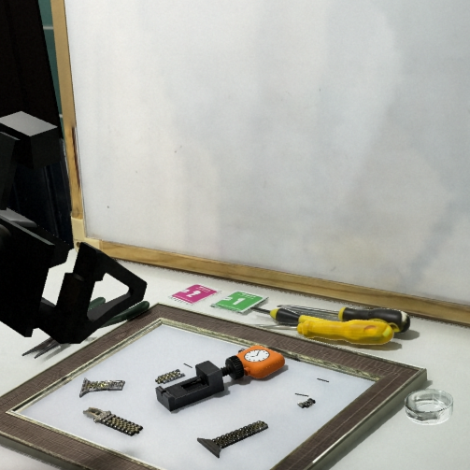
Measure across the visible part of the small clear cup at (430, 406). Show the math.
Real size ≈ 3.7 cm
Opposite edges: (404, 406), (453, 406)
Size in the image = 453 - 404 = 49 px
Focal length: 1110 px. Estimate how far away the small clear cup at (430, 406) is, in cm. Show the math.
Distance = focal length · real size / size in the image = 1110 · 3.7 / 49 = 83.8 cm
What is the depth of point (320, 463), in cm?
83.2
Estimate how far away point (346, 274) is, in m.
1.085
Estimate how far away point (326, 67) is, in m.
1.030
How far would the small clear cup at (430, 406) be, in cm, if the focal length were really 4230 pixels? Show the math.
Distance = focal length · real size / size in the image = 4230 · 3.7 / 49 = 319.4 cm
